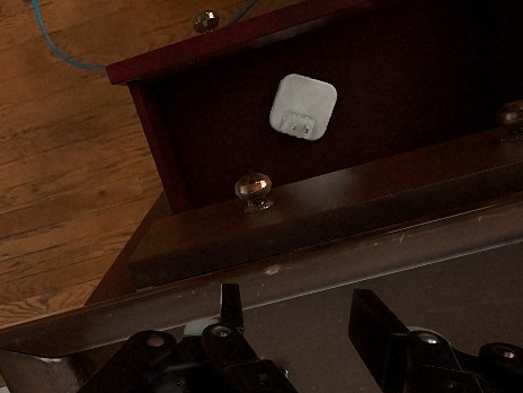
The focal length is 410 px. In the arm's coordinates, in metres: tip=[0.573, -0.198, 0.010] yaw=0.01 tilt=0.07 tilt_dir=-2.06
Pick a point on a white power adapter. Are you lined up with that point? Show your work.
White power adapter: pixel (291, 105)
Where the gripper would land: (282, 270)
Offset right in the picture ≈ 0.034 m
Offset up in the picture ≈ 0.071 m
Picture right, in the arm's axes = (cos(yaw), sin(yaw)) = (cos(0.01), sin(0.01)) = (1.000, 0.010)
Picture up, in the arm's axes = (-sin(yaw), cos(yaw)) = (-0.010, 1.000)
Move = offset right * picture right + offset up * picture up = 0.034 * (1.000, 0.010) + 0.071 * (-0.010, 1.000) = (0.033, 0.071) m
New position = tip + move = (0.573, -0.198) + (0.033, 0.071) = (0.606, -0.127) m
Length of the move = sqrt(0.033^2 + 0.071^2) = 0.078 m
Lined up (within 0.02 m)? 0.078 >= 0.02, so no
